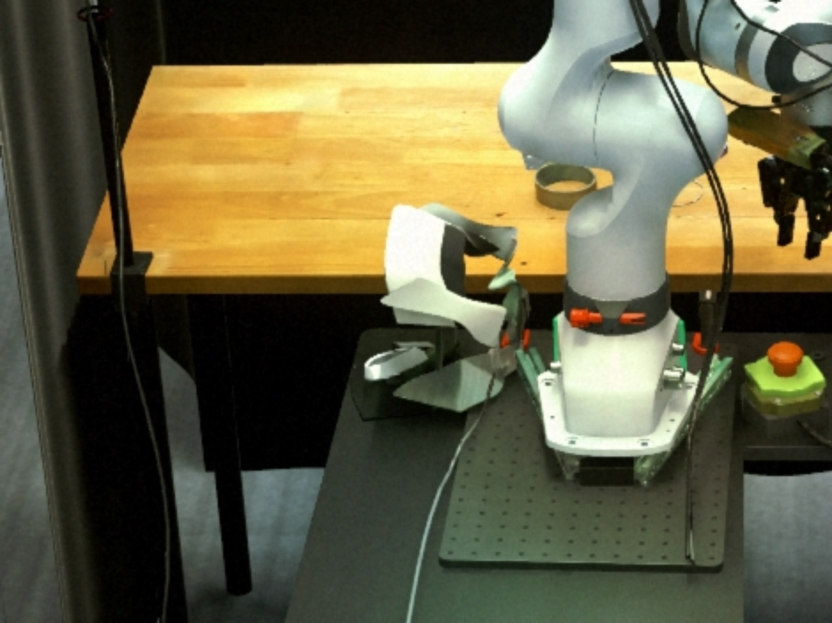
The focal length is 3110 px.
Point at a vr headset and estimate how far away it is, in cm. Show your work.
Pixel: (439, 299)
Opposite edges: (448, 209), (455, 410)
Size in the image = sqrt((455 - 448)^2 + (410 - 209)^2) = 201 px
True size: about 23.9 cm
Depth = focal length * true size / size in the image = 3110 * 23.9 / 201 = 369.8 cm
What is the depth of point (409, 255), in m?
3.478
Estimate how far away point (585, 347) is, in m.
3.425
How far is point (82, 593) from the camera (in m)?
4.105
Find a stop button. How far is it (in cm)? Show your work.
Pixel: (776, 395)
Opposite edges: (785, 342), (785, 437)
Size in the image = 437 - 342 = 95 px
True size: about 10.8 cm
Depth = focal length * true size / size in the image = 3110 * 10.8 / 95 = 353.6 cm
